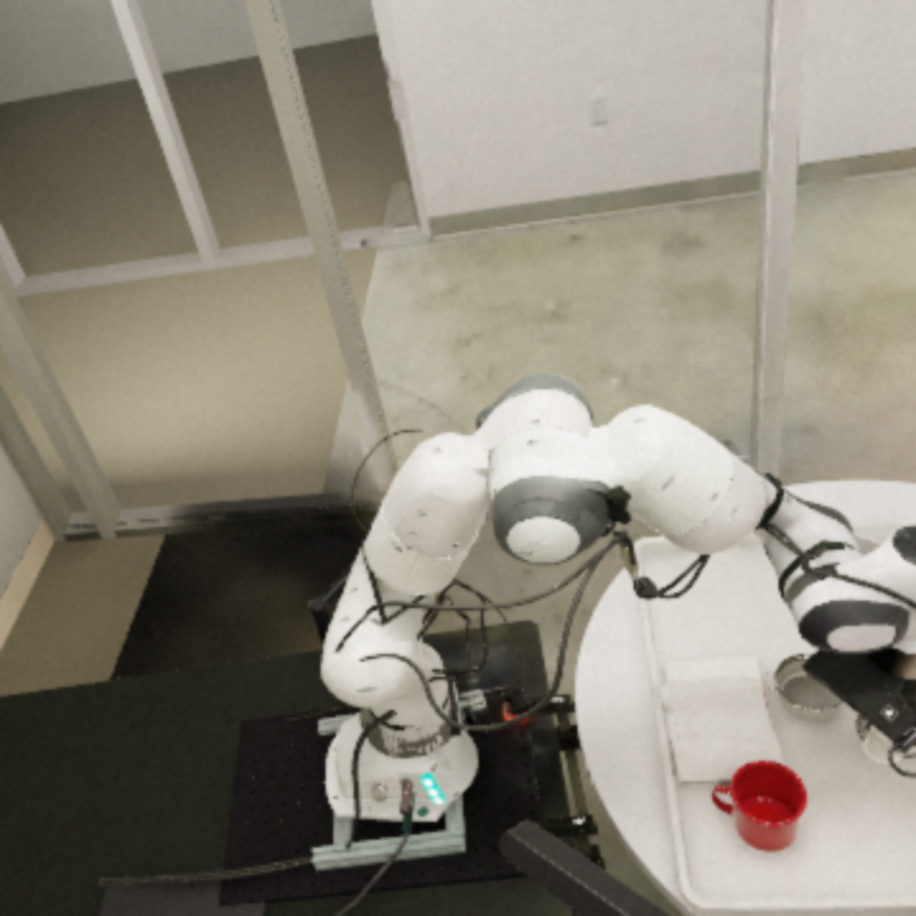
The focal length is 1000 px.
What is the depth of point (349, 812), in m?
1.403
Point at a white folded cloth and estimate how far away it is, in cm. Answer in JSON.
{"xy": [698, 713], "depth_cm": 143.9}
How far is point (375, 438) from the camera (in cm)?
283.1
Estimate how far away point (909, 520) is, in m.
1.666
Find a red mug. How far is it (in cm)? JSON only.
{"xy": [777, 790], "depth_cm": 132.5}
